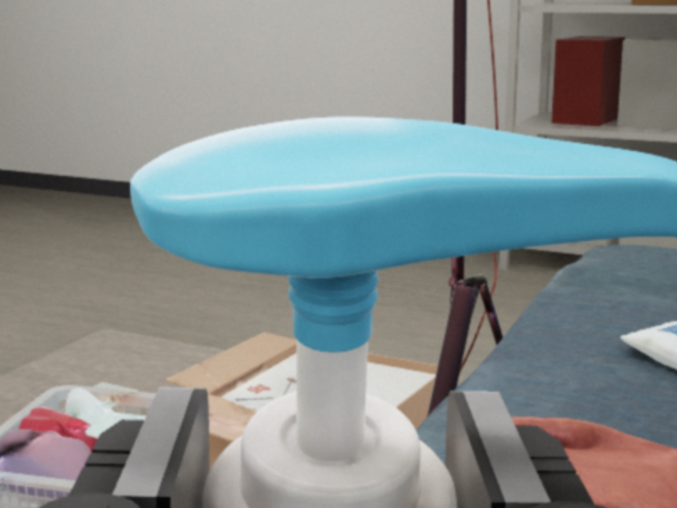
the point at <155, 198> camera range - 12.0 cm
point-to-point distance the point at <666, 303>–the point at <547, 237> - 96.4 cm
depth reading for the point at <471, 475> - 13.4 cm
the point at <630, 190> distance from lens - 11.9 cm
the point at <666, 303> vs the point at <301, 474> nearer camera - the point at <301, 474>
